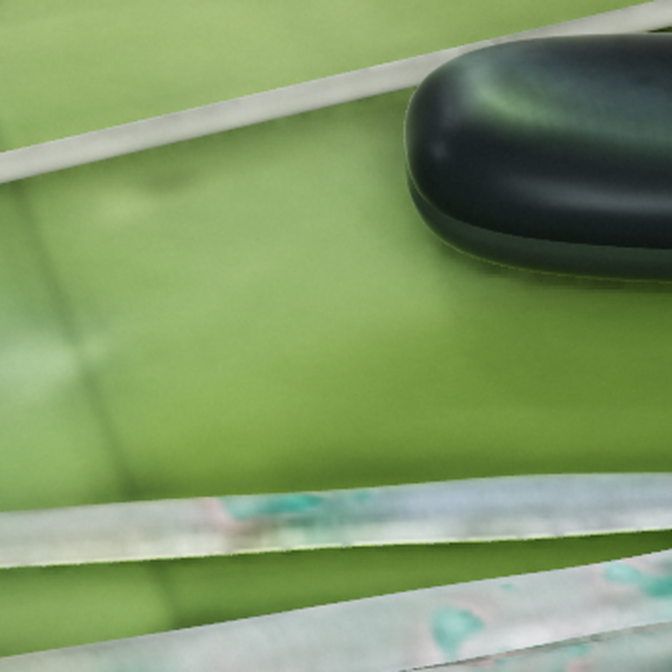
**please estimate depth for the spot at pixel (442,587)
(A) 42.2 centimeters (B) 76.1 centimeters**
B

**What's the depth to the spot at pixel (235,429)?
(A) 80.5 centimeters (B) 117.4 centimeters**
A

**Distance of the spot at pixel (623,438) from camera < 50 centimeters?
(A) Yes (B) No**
B

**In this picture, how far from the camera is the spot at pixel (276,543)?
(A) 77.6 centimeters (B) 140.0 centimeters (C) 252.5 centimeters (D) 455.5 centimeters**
A

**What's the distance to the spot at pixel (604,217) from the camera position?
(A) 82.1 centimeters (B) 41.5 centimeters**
A

